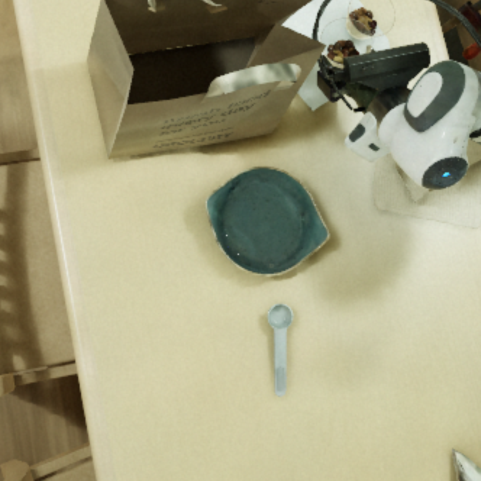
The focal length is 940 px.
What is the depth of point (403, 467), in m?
1.564
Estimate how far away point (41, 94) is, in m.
1.561
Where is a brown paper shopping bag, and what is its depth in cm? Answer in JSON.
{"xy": [249, 78], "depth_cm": 120.8}
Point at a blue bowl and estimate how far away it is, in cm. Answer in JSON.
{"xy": [251, 226], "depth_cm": 158.2}
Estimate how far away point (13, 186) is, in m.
1.844
